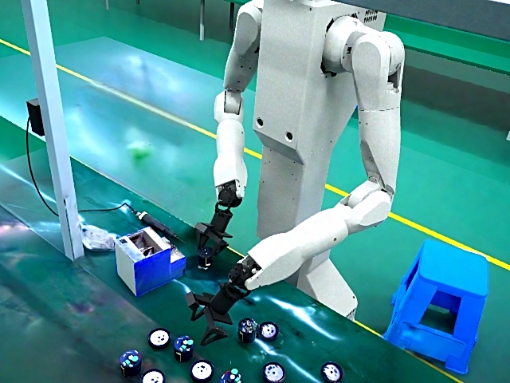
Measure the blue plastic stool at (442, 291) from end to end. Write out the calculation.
True size ~ 53.4 cm
Endpoints: (424, 354), (455, 247)
Size in pixels = sqrt((455 - 424)**2 + (354 - 247)**2) = 111 px
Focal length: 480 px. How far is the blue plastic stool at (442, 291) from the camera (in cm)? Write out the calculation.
Depth = focal length * true size / size in pixels = 480 * 53.4 / 111 = 230.9 cm
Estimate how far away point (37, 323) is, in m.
1.44
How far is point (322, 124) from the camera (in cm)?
148.8
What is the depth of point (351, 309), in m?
2.06
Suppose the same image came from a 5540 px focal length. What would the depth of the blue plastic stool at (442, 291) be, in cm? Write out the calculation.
Depth = focal length * true size / size in pixels = 5540 * 53.4 / 111 = 2665.2 cm
